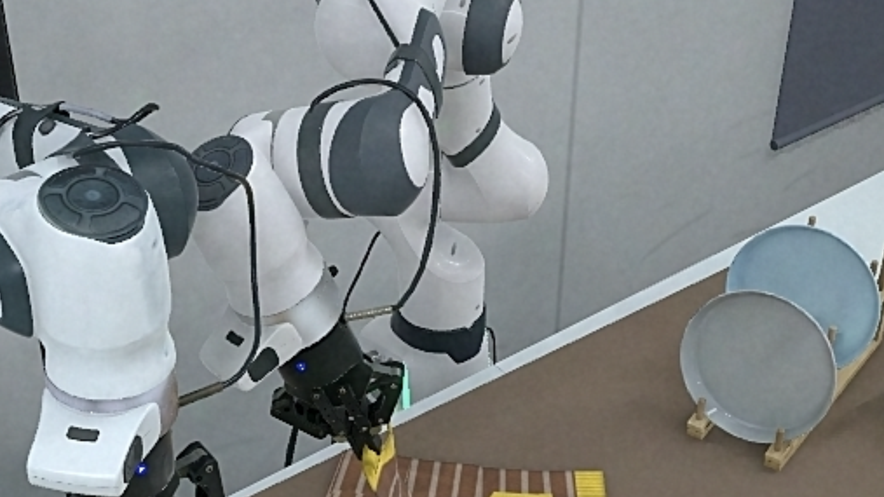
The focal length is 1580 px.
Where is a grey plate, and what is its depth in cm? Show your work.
Pixel: (771, 368)
Edges: (680, 366), (836, 366)
Apparent size = 836 - 680 = 156 px
True size ~ 18.0 cm
Distance = focal length * true size / apparent size = 1580 * 18.0 / 156 = 182.3 cm
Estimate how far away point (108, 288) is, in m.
0.97
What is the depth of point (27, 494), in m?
2.53
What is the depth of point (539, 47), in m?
2.68
